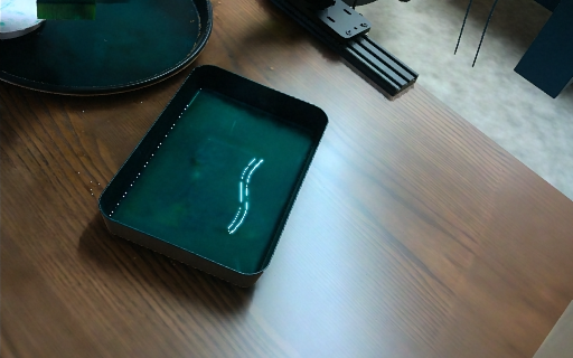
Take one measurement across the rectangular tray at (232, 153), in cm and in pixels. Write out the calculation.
True size ≈ 18.9 cm
Opposite edges: (141, 138), (294, 202)
Apparent size = √((294 − 141)² + (202 − 138)²) = 166 px
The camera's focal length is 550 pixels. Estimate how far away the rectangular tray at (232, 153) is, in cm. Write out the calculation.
Distance from the camera = focal length × true size / apparent size = 550 × 18.9 / 166 = 62.6 cm
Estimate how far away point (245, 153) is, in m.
0.674
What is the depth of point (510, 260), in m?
0.676
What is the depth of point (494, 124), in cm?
201.3
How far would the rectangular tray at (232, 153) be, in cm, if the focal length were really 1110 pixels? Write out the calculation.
Distance from the camera = focal length × true size / apparent size = 1110 × 18.9 / 166 = 126.4 cm
